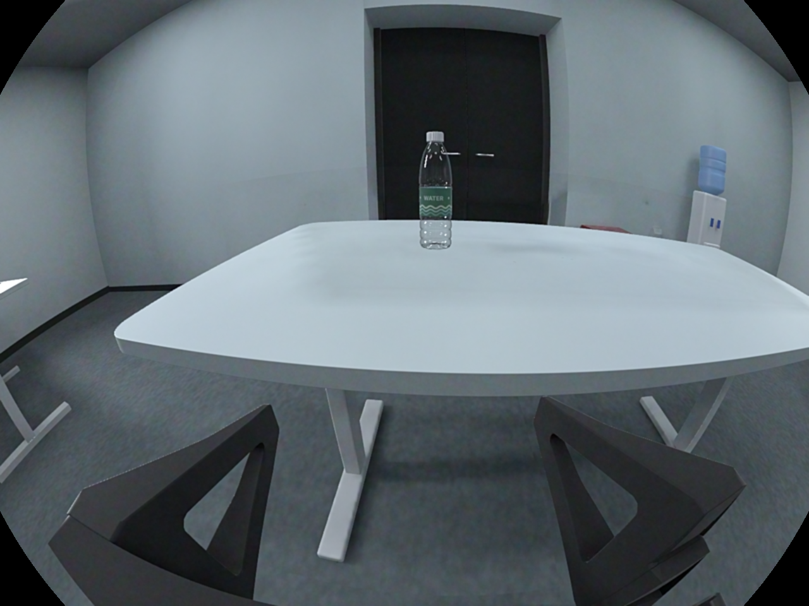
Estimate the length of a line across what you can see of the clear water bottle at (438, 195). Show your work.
Actual size ~ 6.0 cm
Opposite edges: (419, 195), (451, 195)
Size in the image = 451 - 419 = 32 px
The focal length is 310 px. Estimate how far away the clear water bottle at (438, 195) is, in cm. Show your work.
Depth = focal length * actual size / size in the image = 310 * 6.0 / 32 = 58.1 cm
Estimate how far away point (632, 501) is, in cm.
66.3
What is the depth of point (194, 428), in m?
1.01
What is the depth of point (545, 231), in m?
0.80
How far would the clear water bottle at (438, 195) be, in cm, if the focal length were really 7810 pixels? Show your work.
Depth = focal length * actual size / size in the image = 7810 * 6.0 / 32 = 1464.4 cm
